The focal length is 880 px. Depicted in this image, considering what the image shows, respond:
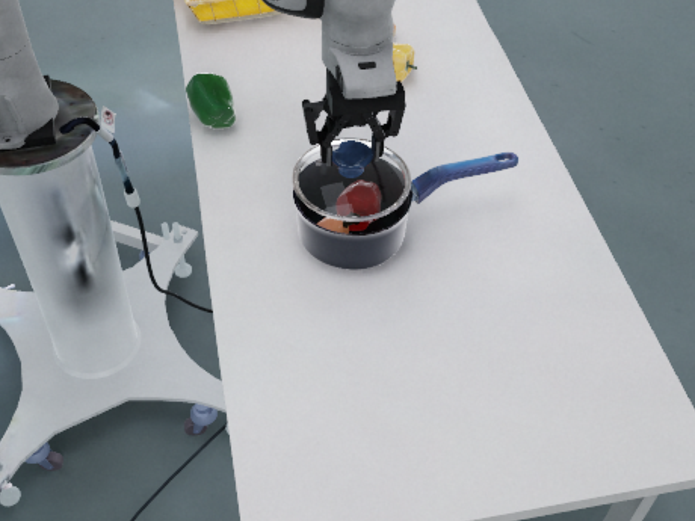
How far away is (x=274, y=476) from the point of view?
1064 millimetres

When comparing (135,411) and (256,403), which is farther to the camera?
(135,411)

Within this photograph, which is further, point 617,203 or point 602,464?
point 617,203

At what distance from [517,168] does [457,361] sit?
0.413 metres

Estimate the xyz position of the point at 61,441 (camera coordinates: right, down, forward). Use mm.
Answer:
(-627, 397, 1932)

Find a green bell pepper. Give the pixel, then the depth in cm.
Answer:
(210,106), 144.7 cm

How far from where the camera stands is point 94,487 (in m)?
1.862

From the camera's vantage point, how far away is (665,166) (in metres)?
2.597

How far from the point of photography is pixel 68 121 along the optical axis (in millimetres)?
1478

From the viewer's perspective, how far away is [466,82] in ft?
5.258

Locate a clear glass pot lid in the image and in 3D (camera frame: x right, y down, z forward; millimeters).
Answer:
[349, 180], at (3, -113, 1242)

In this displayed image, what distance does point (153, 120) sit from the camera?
8.769ft

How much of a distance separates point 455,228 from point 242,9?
2.126ft

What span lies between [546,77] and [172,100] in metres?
1.198

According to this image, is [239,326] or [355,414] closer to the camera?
[355,414]

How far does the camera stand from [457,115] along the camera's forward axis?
1.538 m

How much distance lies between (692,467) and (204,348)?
50.51 inches

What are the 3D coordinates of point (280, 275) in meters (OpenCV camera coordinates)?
(-0.097, 0.022, 1.280)

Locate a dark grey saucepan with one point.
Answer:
(386, 234)

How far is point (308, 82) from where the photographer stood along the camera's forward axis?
1589 millimetres
